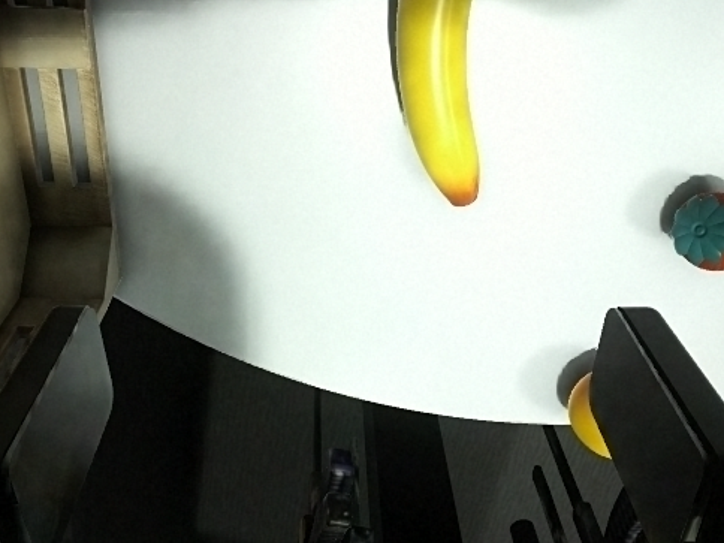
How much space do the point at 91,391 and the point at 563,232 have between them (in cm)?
37.5

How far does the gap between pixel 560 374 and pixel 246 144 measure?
26.1cm

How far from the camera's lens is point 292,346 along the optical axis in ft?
1.591

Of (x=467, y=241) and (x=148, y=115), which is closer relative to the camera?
(x=148, y=115)

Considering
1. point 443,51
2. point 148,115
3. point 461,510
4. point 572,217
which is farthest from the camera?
point 461,510

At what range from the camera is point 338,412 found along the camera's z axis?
148.0cm

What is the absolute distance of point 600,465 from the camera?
1.589 meters

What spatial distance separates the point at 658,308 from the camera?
0.482 meters

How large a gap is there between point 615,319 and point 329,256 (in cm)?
33.9

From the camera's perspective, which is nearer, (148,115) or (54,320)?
(54,320)

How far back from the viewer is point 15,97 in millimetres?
386

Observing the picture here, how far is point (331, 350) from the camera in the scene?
0.488m

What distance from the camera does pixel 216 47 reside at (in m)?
0.385

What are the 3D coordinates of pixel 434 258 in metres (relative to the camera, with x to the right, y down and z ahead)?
(0.045, -0.008, 0.456)

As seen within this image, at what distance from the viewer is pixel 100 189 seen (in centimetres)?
41.5

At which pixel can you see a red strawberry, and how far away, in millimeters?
[696, 235], 419 millimeters

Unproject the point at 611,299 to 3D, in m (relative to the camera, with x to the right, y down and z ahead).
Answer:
(0.158, 0.018, 0.477)

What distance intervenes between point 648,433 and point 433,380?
401mm

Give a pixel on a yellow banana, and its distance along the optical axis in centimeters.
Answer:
(424, 60), 35.8 centimeters
